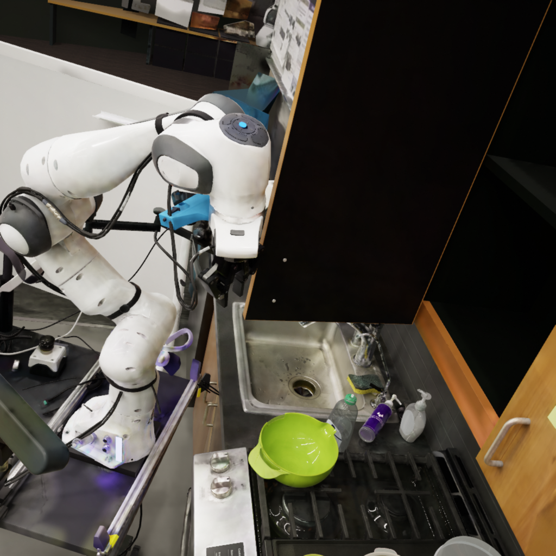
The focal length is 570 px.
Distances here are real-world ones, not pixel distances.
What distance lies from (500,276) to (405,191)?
346 millimetres

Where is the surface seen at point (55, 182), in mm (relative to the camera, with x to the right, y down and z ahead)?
(-373, -161, 954)

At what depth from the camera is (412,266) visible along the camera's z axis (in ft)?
3.85

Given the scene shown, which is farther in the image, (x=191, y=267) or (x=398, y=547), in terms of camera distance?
(x=398, y=547)

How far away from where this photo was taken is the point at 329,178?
100.9 centimetres

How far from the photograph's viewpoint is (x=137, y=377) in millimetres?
1159

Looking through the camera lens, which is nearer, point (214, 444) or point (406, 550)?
point (406, 550)

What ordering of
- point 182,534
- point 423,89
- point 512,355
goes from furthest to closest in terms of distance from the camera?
1. point 182,534
2. point 512,355
3. point 423,89

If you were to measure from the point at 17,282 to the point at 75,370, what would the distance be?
15.38 inches

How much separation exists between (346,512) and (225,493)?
1.023 ft

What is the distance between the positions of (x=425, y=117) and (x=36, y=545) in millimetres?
1981

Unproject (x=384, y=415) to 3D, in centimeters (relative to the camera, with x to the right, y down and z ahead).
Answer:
(31.4, 40.4, 167.8)

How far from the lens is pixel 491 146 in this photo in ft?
3.51

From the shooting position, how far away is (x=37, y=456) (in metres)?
0.57

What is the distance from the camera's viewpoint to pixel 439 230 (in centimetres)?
113.7

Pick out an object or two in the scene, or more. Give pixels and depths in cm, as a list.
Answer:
- green mixing bowl (291, 455): 138.9 cm
- grate (362, 458): 147.2 cm
- clear soap dispenser (415, 424): 163.3 cm
- emergency stop box (48, 362): 153.6 cm

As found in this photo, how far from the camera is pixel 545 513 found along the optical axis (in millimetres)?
790

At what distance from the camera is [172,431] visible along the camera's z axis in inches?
57.82
